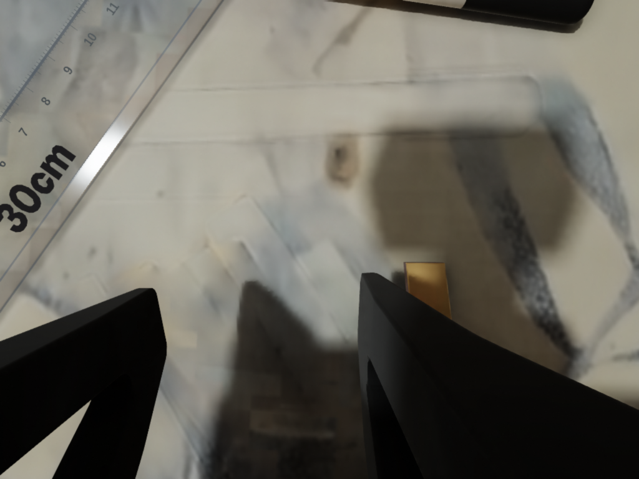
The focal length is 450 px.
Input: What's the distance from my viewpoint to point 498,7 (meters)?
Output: Approx. 0.112 m.
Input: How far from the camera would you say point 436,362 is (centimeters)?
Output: Approx. 3.5 cm.
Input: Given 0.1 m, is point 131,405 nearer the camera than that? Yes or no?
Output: Yes.
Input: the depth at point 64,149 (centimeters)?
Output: Approx. 11.8 cm.
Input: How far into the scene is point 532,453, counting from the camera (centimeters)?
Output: Approx. 2.3 cm.
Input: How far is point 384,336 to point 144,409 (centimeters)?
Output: Approx. 4.4 cm.
